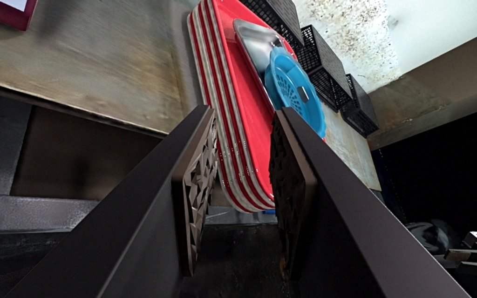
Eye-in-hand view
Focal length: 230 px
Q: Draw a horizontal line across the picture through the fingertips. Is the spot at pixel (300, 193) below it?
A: Yes.
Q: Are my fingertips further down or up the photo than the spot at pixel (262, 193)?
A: Up.
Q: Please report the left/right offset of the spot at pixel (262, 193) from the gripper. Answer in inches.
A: Right 1.1 in.
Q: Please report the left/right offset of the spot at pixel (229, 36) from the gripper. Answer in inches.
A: Left 1.3 in.
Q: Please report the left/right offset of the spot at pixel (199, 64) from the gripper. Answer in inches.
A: Left 3.4 in.
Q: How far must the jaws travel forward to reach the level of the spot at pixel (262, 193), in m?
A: 0.207 m.
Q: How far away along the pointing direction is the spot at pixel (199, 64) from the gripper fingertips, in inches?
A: 15.0 in.
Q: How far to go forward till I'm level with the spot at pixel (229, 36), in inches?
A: 17.0 in.
